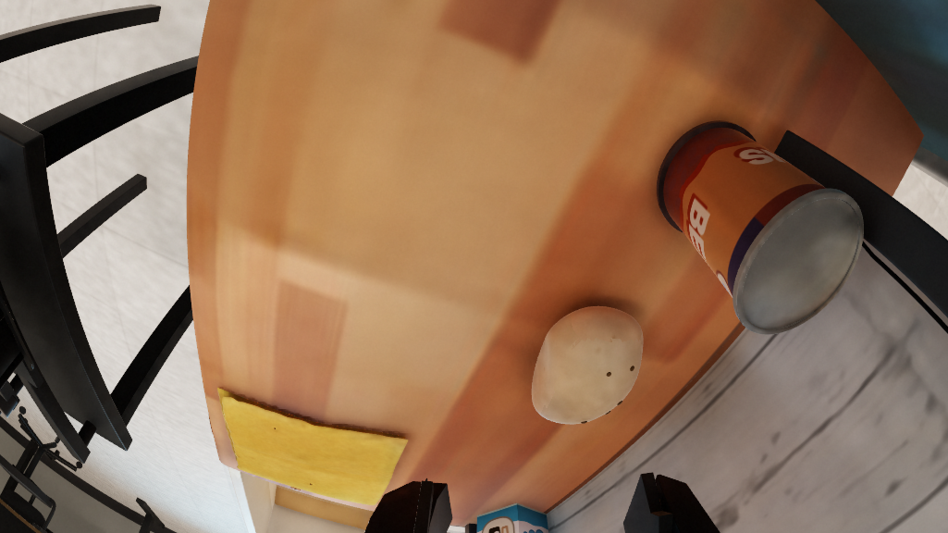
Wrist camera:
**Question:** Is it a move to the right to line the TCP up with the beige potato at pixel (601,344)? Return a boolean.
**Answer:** True

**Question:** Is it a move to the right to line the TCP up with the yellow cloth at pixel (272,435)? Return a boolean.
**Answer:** False

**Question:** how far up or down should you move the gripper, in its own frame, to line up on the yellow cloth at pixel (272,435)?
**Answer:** Down: 3.1 inches

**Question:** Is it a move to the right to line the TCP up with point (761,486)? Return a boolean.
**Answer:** True

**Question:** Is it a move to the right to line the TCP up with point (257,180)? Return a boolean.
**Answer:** False

